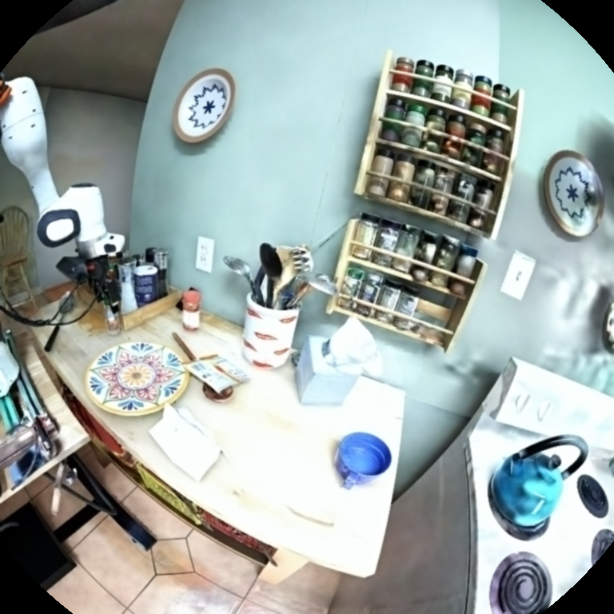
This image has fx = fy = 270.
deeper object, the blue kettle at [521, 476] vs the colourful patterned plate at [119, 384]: The colourful patterned plate
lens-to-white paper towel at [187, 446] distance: 396 millimeters
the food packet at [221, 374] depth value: 577 millimeters
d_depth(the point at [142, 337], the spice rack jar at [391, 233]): 123 millimeters
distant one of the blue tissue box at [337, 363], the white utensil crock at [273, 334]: The white utensil crock
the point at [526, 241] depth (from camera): 481 millimeters
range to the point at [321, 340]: 604 millimeters
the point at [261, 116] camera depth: 613 millimeters
